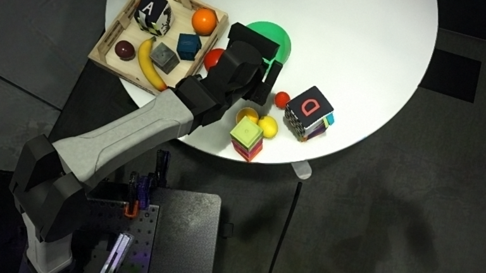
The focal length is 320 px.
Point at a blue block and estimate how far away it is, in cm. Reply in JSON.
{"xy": [184, 48], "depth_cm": 87.8}
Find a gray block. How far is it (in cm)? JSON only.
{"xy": [171, 62], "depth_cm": 89.0}
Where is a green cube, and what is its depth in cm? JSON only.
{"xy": [242, 131], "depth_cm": 70.7}
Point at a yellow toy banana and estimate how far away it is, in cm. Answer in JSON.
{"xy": [143, 54], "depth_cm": 89.7}
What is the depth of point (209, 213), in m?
0.768
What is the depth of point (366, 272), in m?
1.442
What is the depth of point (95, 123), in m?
1.685
